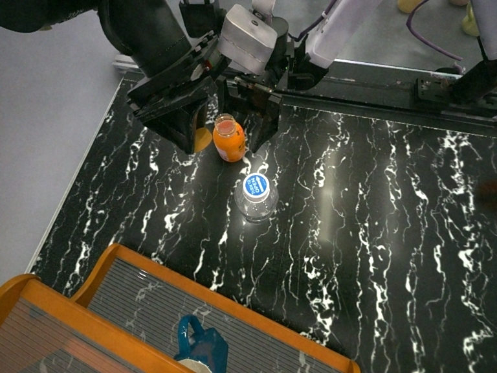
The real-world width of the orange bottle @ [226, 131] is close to 6.3 centimetres.
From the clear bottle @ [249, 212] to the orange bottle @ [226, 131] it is 17.5 centimetres.
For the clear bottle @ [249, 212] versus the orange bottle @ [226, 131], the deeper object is the orange bottle.
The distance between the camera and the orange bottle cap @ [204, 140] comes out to 26.2 centimetres.
